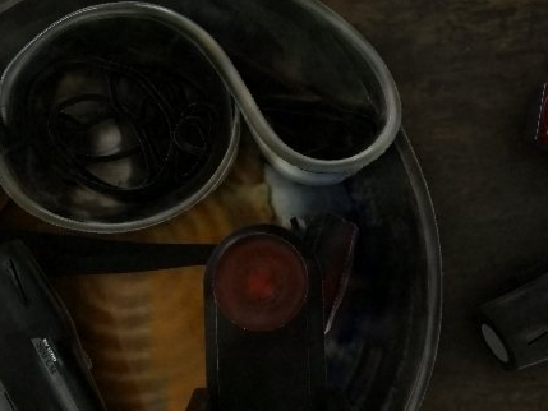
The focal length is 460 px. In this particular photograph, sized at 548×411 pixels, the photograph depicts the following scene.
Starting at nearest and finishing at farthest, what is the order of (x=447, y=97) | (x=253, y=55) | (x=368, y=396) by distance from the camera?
(x=368, y=396) < (x=253, y=55) < (x=447, y=97)

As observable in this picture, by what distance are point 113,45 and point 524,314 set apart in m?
0.23

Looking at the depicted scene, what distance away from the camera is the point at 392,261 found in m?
0.21

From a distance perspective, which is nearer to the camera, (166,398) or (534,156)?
(166,398)

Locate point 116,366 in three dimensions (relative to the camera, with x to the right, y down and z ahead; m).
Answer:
(-0.076, 0.077, 0.220)

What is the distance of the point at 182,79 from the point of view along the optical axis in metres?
0.22

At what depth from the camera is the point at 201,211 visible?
0.23 meters

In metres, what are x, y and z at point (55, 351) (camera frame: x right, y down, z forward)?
(-0.092, 0.061, 0.192)

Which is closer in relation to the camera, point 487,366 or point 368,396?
point 368,396

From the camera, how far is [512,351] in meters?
0.20

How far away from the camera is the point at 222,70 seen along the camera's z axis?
190 millimetres

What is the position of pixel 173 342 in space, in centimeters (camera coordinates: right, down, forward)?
(-4.9, 6.6, 22.1)

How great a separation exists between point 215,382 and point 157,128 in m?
0.12

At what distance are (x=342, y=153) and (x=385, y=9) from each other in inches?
3.55

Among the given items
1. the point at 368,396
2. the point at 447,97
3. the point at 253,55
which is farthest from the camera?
the point at 447,97

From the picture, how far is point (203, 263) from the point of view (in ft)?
0.73

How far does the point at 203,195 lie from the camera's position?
0.627 feet

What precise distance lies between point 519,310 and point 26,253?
222 mm

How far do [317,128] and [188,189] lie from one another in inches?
2.66

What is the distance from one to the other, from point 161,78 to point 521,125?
18.8 centimetres

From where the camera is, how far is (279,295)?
5.72 inches

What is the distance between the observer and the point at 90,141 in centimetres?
22.6
